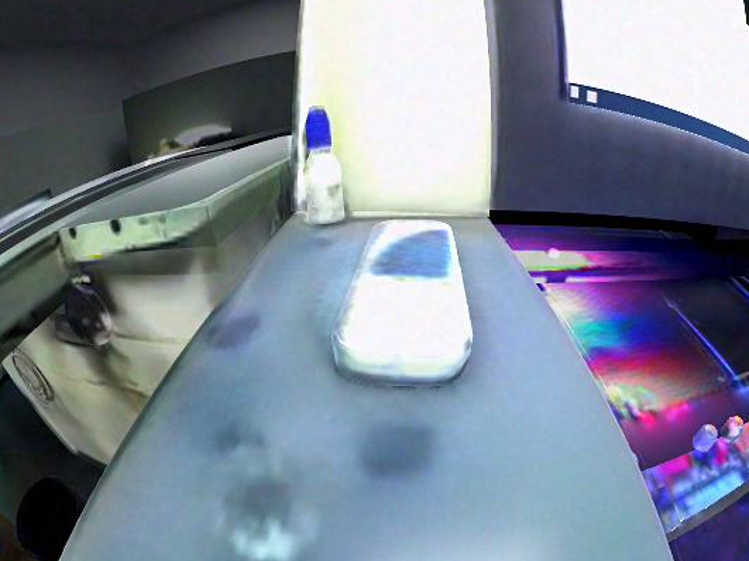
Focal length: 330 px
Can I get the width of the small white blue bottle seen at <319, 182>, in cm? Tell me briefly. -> 2.6 cm, roughly.
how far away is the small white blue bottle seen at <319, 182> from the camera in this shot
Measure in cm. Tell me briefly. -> Its depth is about 21.3 cm.
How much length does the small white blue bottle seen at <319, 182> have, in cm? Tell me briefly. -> Somewhere around 5.3 cm.
